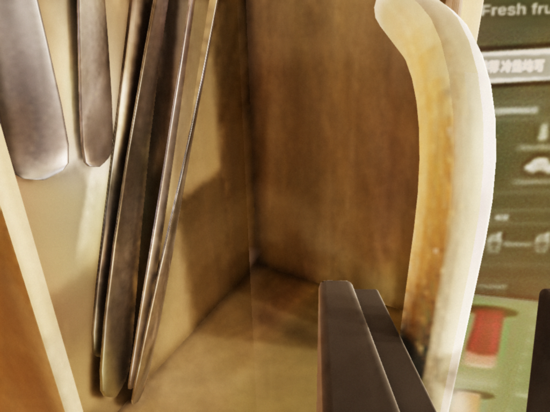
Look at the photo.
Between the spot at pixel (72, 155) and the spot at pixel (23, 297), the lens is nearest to the spot at pixel (23, 297).
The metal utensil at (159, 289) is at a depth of 27.8 cm.
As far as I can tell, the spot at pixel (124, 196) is 25.2 cm from the camera.
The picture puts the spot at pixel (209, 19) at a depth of 25.6 cm.
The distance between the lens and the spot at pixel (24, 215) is 15.5 cm.
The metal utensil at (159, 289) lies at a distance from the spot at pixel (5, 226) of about 13.3 cm.
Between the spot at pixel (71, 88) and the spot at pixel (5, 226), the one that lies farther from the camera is the spot at pixel (71, 88).
